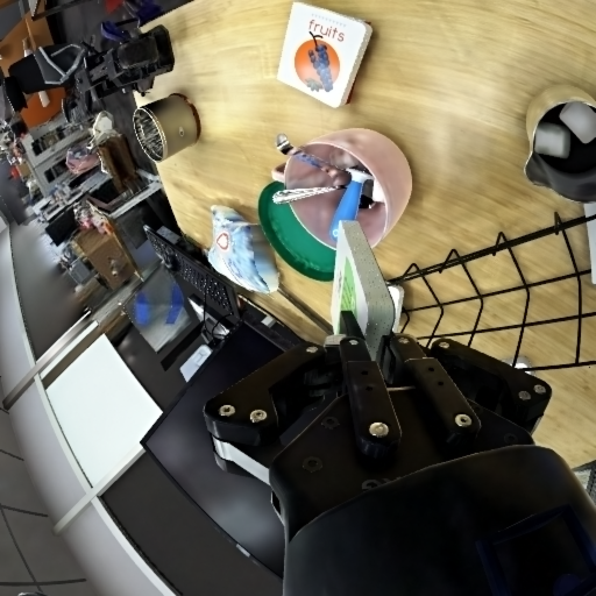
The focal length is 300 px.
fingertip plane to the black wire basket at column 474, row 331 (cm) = 12.4
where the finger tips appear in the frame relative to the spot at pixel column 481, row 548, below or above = above
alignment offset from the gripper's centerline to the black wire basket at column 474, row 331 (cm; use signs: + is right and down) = 16.9, 7.0
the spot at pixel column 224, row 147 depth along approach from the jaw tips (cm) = 37.5
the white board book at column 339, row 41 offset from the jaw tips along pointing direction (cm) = 12.6
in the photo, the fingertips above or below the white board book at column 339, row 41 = below
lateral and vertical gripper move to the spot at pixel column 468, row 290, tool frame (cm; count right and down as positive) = 17.9, 3.5
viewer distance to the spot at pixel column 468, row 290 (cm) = 34.0
